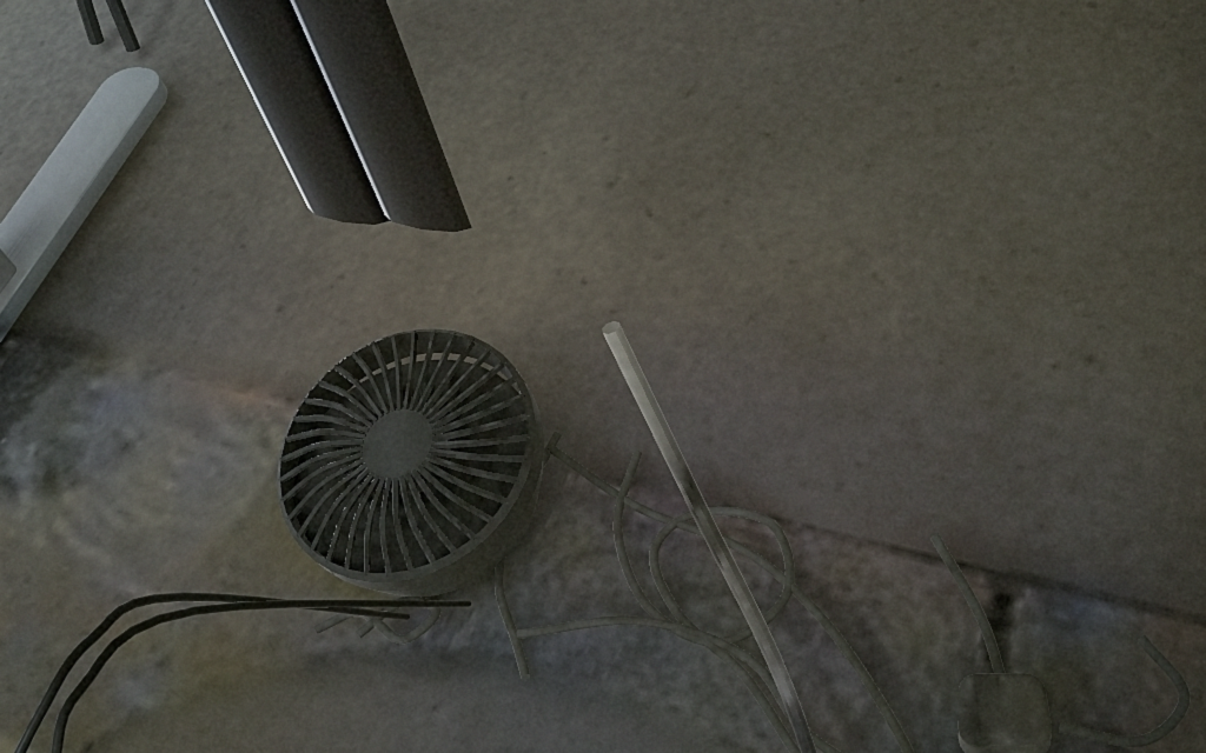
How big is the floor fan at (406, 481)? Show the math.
Physical span ≈ 21.2 cm
Edges: (382, 592), (441, 329)
Span in pixels = sqrt((441 - 382)^2 + (592 - 329)^2) = 270 px
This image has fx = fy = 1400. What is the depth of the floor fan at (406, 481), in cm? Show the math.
Distance = focal length * physical span / span in pixels = 1400 * 21.2 / 270 = 109.9 cm
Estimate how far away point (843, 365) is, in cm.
109.6
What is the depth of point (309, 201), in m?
0.14
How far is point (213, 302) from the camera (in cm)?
128.8
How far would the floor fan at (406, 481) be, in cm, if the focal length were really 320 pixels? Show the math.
Distance = focal length * physical span / span in pixels = 320 * 21.2 / 270 = 25.1 cm
